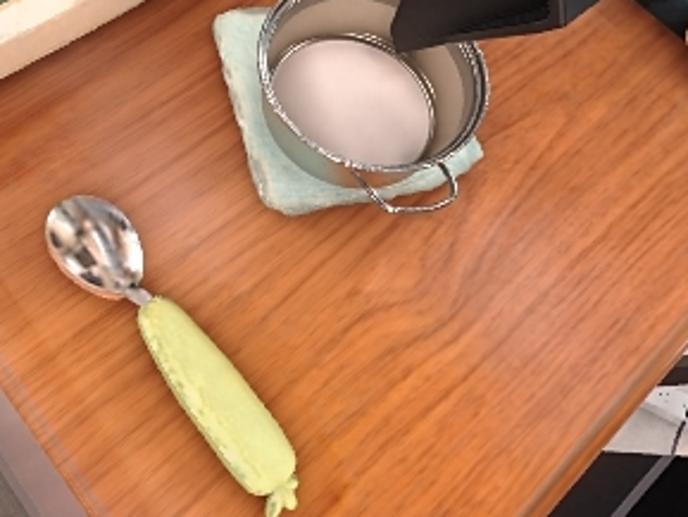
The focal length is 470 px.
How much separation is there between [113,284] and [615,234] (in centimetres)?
24.3

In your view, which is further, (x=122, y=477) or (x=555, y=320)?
(x=555, y=320)

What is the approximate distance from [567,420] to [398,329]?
8.2 centimetres

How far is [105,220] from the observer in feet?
0.592

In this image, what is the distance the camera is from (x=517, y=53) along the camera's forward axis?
30.0 cm

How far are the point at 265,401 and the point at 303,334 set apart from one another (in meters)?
0.033

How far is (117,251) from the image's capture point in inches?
7.14

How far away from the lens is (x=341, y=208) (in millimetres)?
230

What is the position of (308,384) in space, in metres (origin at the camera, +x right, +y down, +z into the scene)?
(-0.019, 0.053, 0.195)

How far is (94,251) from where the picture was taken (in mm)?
178

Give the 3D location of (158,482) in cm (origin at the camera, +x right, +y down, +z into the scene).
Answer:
(-7.3, 8.6, 16.0)

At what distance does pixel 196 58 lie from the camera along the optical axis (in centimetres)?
23.0

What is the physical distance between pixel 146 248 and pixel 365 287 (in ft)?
0.324

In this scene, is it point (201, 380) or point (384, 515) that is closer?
point (201, 380)

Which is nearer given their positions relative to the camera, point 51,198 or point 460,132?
point 51,198

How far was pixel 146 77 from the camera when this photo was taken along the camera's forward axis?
0.217 m

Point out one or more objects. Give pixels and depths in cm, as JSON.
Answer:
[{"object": "blue cloth", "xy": [274, 184], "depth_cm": 21.4}, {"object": "silver pot", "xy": [348, 120], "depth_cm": 23.6}, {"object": "green-handled utensil", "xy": [265, 468], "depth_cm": 16.5}]

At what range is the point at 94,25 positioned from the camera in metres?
0.208
